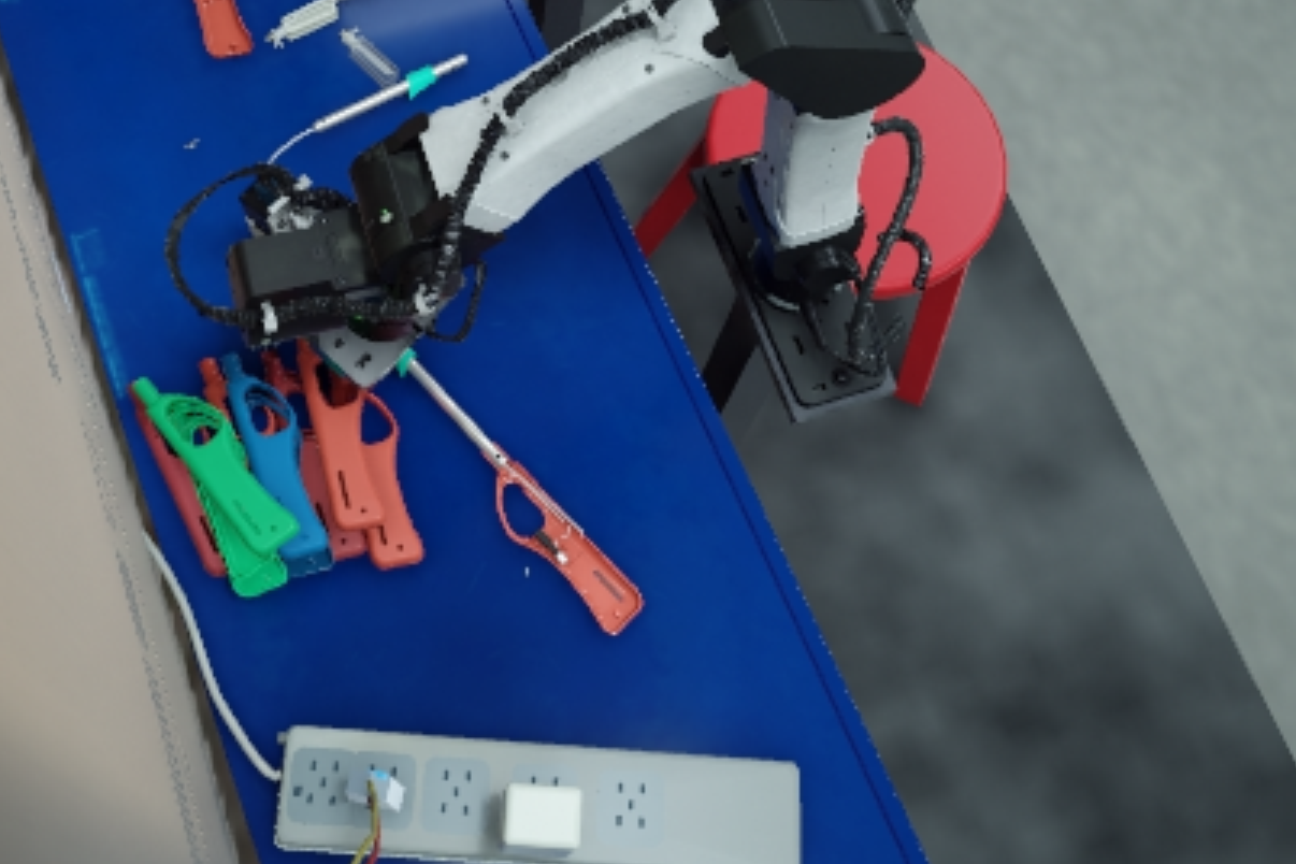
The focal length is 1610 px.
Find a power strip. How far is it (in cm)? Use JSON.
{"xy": [459, 797], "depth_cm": 101.0}
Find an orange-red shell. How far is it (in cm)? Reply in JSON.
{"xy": [401, 533], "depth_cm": 108.7}
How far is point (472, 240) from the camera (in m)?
0.88
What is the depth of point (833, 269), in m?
1.06
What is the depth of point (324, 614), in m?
1.08
